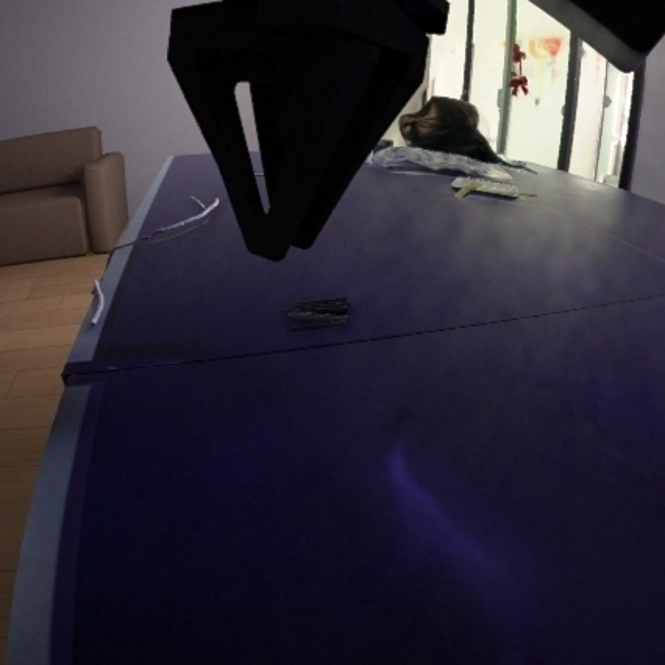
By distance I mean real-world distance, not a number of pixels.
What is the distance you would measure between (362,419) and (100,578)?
0.17 m

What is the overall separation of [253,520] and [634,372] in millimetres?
300

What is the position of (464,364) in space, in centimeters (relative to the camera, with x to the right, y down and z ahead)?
(9.5, 2.4, 31.6)

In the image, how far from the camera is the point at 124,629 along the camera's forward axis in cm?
13.7

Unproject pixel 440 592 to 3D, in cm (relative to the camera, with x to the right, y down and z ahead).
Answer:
(4.2, 10.7, 16.0)

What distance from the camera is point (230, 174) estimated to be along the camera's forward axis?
0.460 ft

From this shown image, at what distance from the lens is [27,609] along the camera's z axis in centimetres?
13.4

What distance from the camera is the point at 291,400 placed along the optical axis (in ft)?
0.91

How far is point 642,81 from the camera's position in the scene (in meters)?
1.17

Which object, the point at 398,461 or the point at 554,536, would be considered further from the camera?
the point at 398,461

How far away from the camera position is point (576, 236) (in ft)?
2.17

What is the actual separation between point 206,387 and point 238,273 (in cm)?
20.2

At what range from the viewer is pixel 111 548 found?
0.17 metres

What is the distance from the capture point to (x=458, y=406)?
0.893 feet

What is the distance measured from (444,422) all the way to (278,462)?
100 millimetres

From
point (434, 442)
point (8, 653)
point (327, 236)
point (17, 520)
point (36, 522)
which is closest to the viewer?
point (8, 653)

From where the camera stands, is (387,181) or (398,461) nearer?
(398,461)

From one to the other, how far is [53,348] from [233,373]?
1813 mm

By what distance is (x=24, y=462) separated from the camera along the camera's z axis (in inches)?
44.29

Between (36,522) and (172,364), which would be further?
(172,364)

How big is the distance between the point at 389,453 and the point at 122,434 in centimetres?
15.2

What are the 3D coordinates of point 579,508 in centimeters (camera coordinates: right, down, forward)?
(12.3, 9.1, 19.3)

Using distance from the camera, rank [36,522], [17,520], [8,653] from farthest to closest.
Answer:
[17,520]
[36,522]
[8,653]
